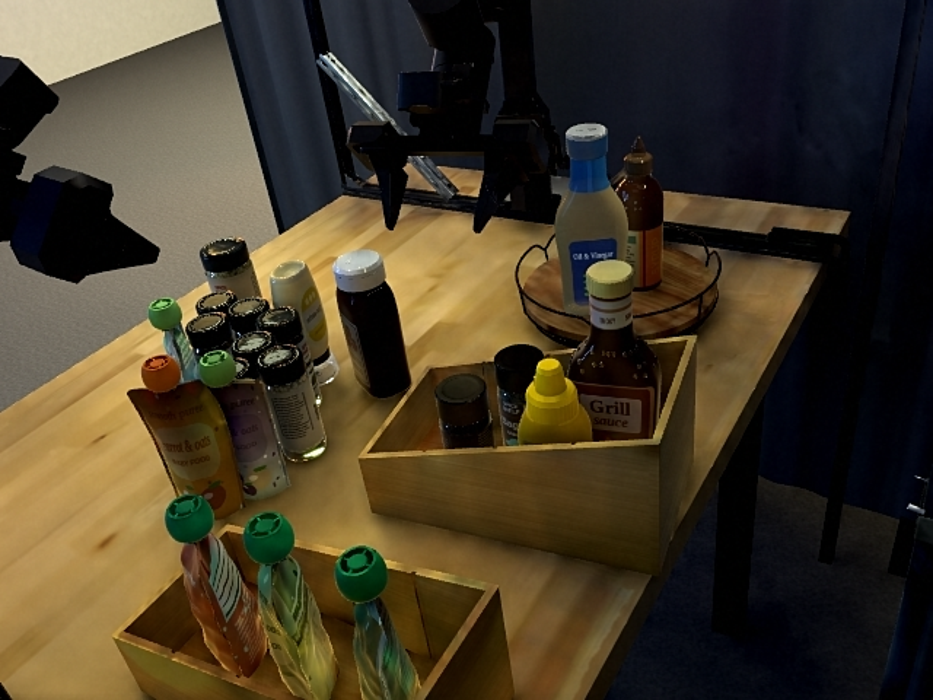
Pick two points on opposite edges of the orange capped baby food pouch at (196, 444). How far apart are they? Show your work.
Physical span ≈ 6.9 cm
Edge pixels: (162, 461), (228, 429)
Span in the image = √((228 - 162)² + (461 - 429)²) = 73 px
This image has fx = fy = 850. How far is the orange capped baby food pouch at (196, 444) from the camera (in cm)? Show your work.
Distance from the camera = focal length · physical span / span in the image = 850 · 6.9 / 73 = 80.3 cm
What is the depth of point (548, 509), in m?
0.68
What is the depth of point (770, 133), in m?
1.47
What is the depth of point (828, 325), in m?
1.60
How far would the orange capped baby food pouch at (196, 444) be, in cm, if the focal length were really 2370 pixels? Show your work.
Distance from the camera = focal length · physical span / span in the image = 2370 · 6.9 / 73 = 224.0 cm
